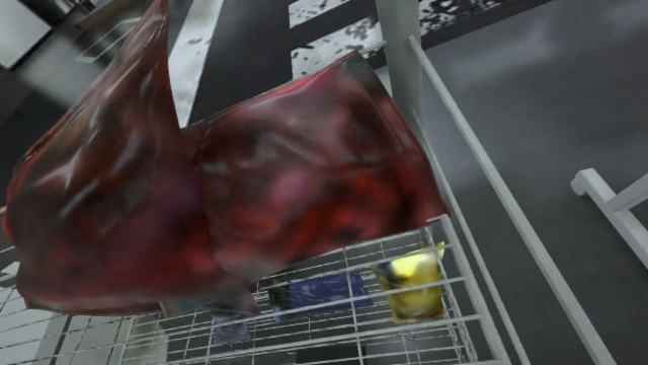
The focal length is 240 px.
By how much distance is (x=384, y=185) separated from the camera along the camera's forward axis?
6.40 inches

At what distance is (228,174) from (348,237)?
9.5cm

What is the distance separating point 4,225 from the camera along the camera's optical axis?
191mm

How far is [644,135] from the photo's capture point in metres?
0.719

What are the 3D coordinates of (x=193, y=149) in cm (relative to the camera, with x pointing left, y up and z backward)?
(8.6, 2.2, -16.0)

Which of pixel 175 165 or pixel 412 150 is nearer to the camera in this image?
pixel 175 165

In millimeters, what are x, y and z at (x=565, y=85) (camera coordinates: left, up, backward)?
(-872, 349, -878)

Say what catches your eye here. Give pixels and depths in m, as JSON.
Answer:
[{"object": "red packet", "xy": [259, 186], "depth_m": 0.160}, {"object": "white wire rack", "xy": [479, 310], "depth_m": 0.141}, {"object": "red bag", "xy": [74, 234], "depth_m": 0.142}]

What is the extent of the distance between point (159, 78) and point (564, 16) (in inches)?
61.38

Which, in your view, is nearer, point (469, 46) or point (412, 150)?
point (412, 150)

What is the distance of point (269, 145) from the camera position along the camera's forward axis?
6.20 inches

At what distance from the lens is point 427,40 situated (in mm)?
1253

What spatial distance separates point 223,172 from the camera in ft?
0.522

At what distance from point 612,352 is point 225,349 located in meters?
1.052

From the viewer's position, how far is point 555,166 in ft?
2.499

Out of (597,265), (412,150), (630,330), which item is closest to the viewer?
(412,150)

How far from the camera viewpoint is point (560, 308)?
60.4cm

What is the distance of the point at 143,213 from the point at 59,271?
0.303 ft
